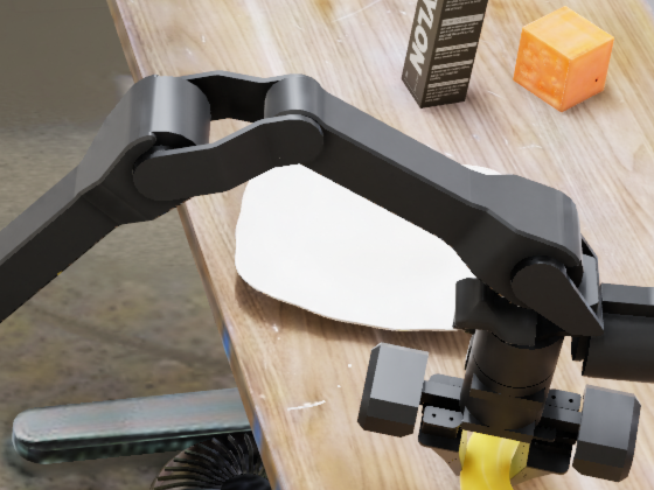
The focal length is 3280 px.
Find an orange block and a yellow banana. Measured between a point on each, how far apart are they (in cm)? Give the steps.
Orange block: at (552, 72), depth ≈ 266.8 cm
Yellow banana: at (485, 473), depth ≈ 226.8 cm
Gap in the image plane ≈ 32.0 cm
Depth gap = 266.8 − 226.8 = 40.0 cm
Distance = √(gap in the image plane² + depth gap²) = √(32.0² + 40.0²) = 51.2 cm
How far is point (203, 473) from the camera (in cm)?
350.6
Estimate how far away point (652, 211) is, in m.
2.585
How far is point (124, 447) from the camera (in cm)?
357.8
